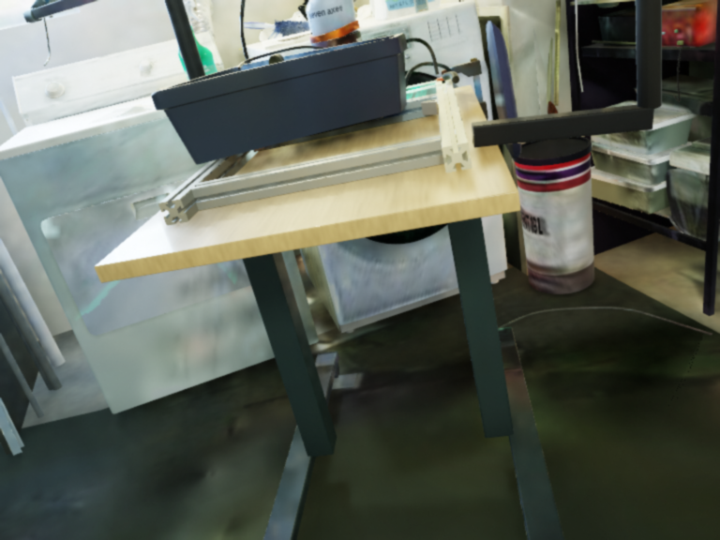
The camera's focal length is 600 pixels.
farther from camera (the point at <10, 468> vs the point at <649, 83>): The point at <10, 468>.
farther from camera (the point at <718, 181> vs the point at <270, 390>): The point at <270, 390>.
farther from camera (the point at <342, 504> vs the point at <180, 90>): The point at <342, 504>.
lens-to-point at <154, 6> distance: 2.48 m.
3D dist the point at <180, 90> to the point at <154, 6>: 1.64 m.
